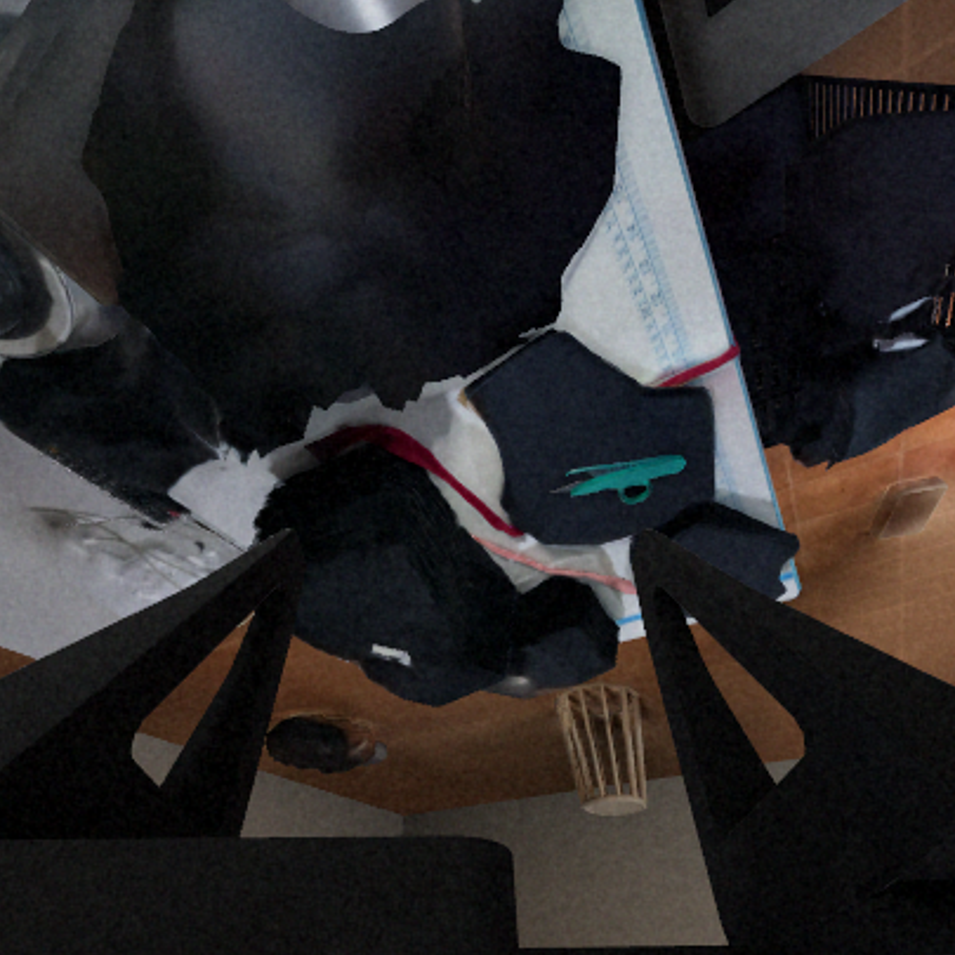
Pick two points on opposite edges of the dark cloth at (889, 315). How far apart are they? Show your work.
Real size ≈ 39.2 cm
Edge pixels: (886, 440), (895, 113)
Size in the image = √((895 − 886)² + (440 − 113)²) = 327 px
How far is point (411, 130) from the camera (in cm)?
19.3
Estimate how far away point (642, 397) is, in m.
0.371
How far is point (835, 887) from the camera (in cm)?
6.0
